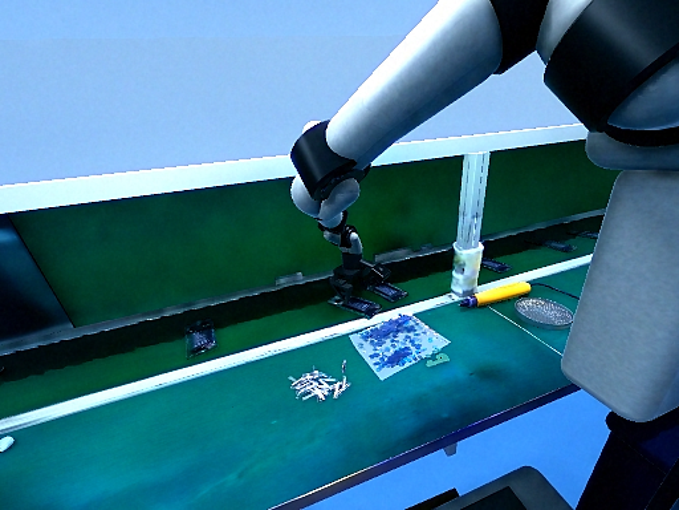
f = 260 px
Query: Tell me: the blotchy square sheet located at x=399, y=335 or the spot at x=165, y=413, which is nearer the camera?
Result: The spot at x=165, y=413
Query: So how far away from us is the round mesh tray located at x=561, y=316 in this picture?
Result: 0.638 m
Query: Find how much deeper the spot at x=558, y=286 is than the upright post located at x=472, y=174 in this image.
Result: 0.144 m
Query: how far is it the blotchy square sheet located at x=399, y=335 to the upright post located at x=472, y=174
Result: 0.434 m
Query: Please report the distance between the lens and the spot at x=612, y=389.
Result: 0.300 m
